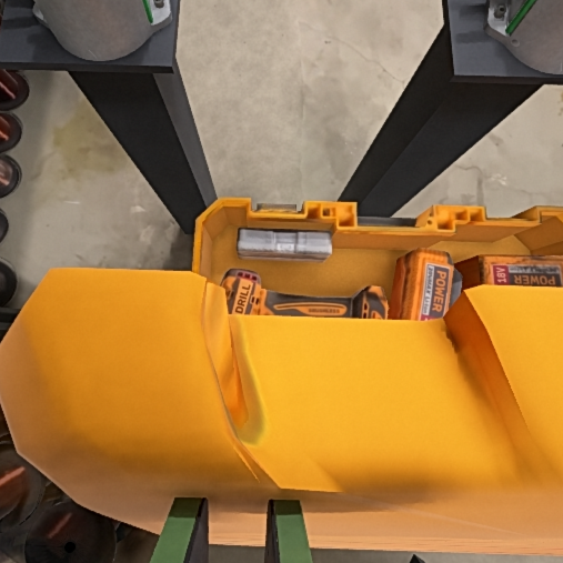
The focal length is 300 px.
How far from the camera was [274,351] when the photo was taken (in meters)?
0.081

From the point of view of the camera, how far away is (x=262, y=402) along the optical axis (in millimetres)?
75

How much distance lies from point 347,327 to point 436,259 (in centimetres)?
35.2

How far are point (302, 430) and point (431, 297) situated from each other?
35.6 cm

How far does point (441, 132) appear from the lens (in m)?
0.624

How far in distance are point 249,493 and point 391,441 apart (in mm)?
38

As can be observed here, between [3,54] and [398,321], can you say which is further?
[3,54]

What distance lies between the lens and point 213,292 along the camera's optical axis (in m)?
0.077

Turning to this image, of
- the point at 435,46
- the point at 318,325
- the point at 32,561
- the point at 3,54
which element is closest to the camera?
the point at 318,325

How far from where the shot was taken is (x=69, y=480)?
2.91 inches

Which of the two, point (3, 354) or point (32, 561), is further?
point (32, 561)

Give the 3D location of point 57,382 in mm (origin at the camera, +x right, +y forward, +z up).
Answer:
(-49, 62, -22)

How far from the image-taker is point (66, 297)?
0.216 ft

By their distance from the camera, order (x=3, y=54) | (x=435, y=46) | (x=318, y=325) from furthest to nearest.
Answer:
(x=435, y=46) > (x=3, y=54) > (x=318, y=325)

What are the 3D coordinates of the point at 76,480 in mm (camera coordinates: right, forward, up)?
(-52, 72, -50)

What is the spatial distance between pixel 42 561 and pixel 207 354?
1.307 meters

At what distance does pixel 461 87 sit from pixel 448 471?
617mm

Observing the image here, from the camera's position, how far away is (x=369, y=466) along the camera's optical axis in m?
0.075

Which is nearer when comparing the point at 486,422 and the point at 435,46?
the point at 486,422

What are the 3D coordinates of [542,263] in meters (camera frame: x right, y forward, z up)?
(0.322, 0.402, 0.022)

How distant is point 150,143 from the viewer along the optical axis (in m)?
0.638

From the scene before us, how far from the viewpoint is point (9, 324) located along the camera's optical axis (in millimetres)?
751

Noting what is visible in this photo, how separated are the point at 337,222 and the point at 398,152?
0.440 m
